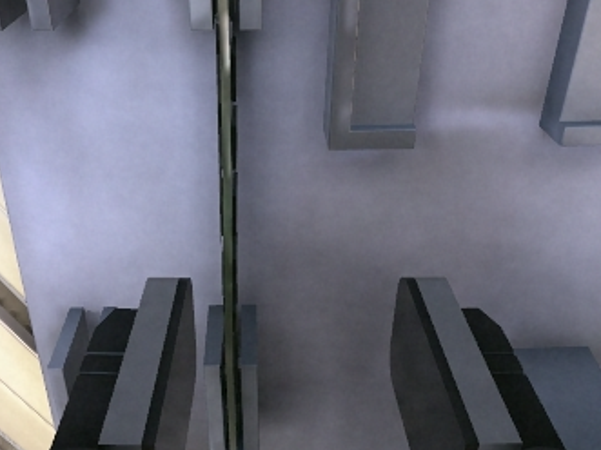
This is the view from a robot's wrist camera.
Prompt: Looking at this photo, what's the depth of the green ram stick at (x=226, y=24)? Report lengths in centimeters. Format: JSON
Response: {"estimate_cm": 10.5}

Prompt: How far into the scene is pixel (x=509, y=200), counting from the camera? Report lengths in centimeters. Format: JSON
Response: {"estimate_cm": 16.1}

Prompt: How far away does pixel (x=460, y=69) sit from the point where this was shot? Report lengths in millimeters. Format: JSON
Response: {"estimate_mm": 143}

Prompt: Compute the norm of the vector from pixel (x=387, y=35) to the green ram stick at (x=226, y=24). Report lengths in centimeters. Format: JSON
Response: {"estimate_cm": 3.8}

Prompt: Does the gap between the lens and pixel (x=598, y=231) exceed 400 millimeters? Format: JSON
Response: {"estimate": false}

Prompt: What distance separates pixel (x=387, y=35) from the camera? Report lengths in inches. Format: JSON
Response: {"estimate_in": 5.1}

